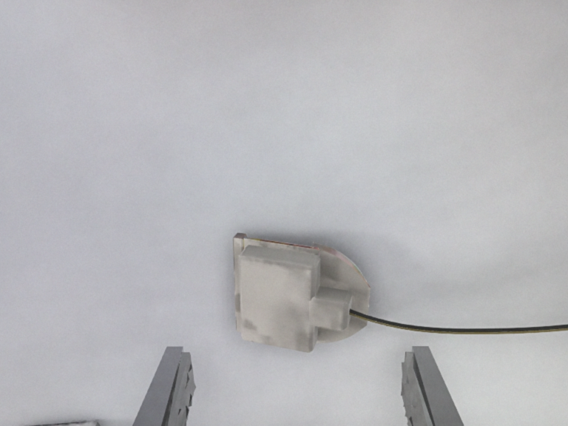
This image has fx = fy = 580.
**Would you say pixel [505, 58] lies more than 4 in from where the camera is? (Y/N)**
Y

**Are the camera and pixel [102, 296] separated by more than 10 in? (Y/N)**
N

**Which one is closer up, pixel [146, 333] or pixel [289, 48]?**
It's pixel [289, 48].

**What's the camera's distance to pixel [325, 262], in inches?**
About 6.7 in.

**What's the depth of pixel [375, 194] in this frame, in inches?**
Close to 6.7 in.

**Estimate the camera's range to pixel [268, 304]. Give it in inches.**
Approximately 6.8 in.

